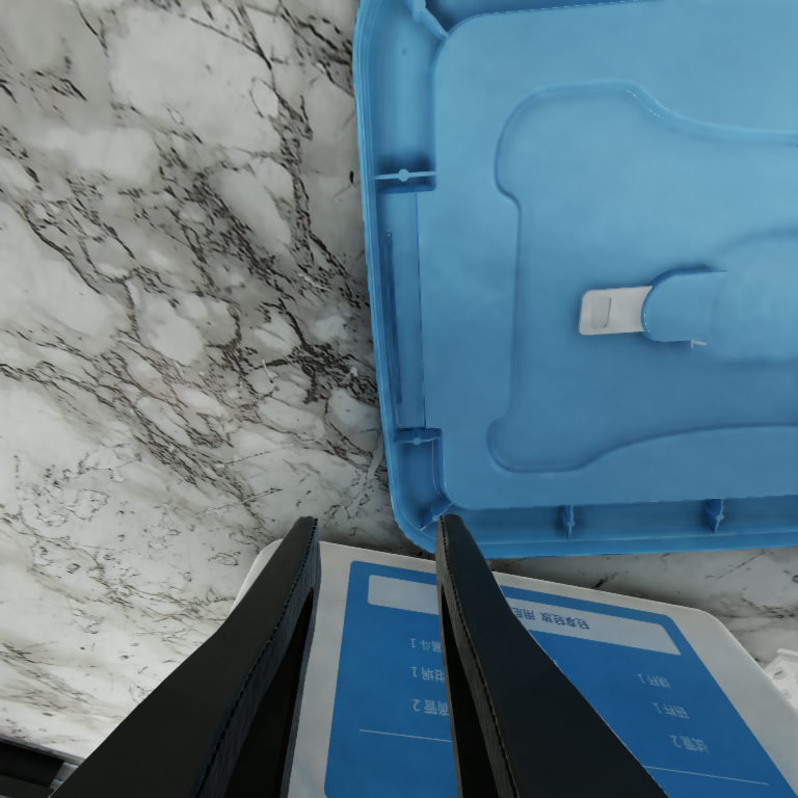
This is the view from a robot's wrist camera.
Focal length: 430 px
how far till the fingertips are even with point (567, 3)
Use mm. 123
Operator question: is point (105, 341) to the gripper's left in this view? yes
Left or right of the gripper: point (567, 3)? right
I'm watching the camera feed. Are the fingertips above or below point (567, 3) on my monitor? below
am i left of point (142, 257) no
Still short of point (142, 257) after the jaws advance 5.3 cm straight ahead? yes
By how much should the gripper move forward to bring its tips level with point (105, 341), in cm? 10.9
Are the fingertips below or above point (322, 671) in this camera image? above
